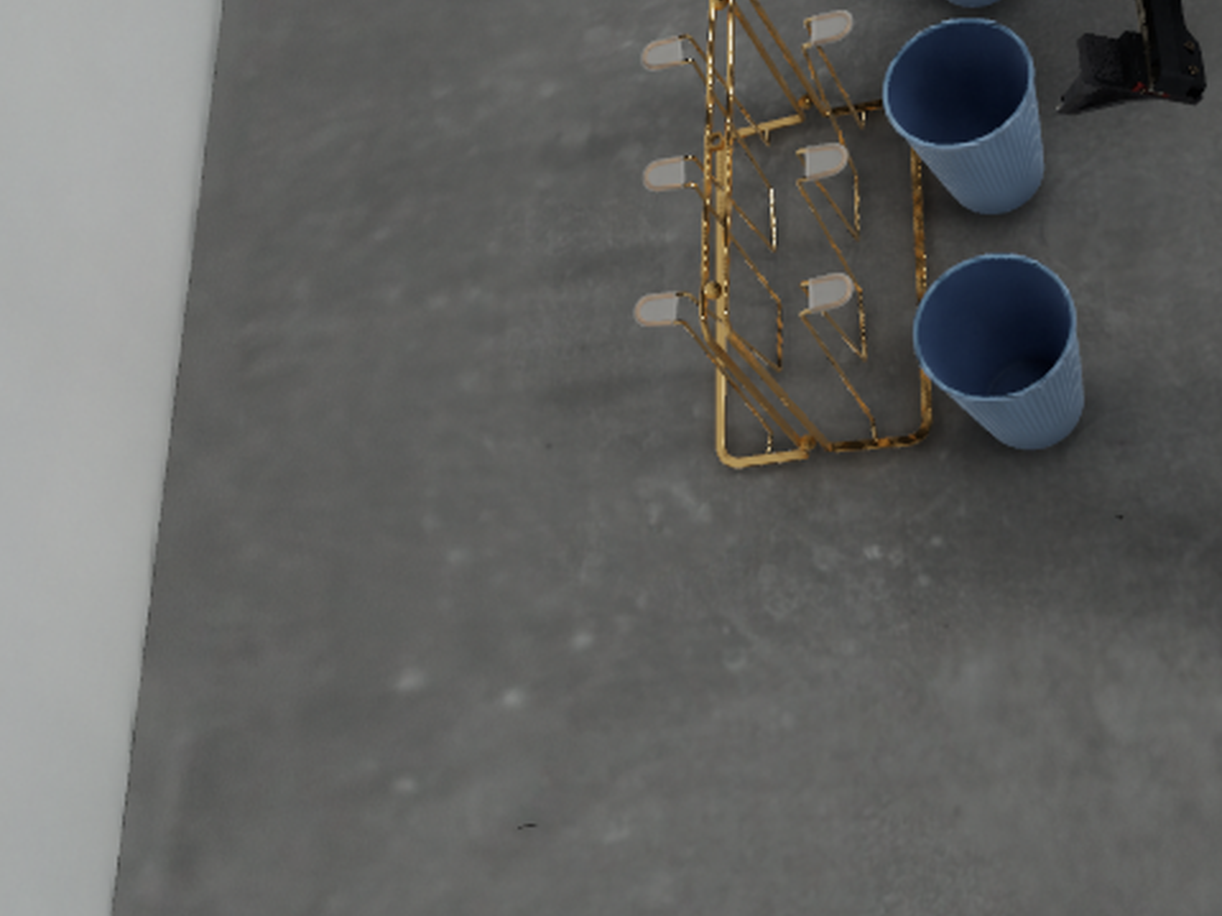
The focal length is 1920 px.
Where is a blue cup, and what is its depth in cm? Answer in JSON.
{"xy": [1026, 373], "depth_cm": 108.1}
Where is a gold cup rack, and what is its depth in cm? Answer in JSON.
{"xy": [656, 52], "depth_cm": 110.5}
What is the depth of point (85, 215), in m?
1.289
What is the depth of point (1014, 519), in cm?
105.1
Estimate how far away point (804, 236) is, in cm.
118.1
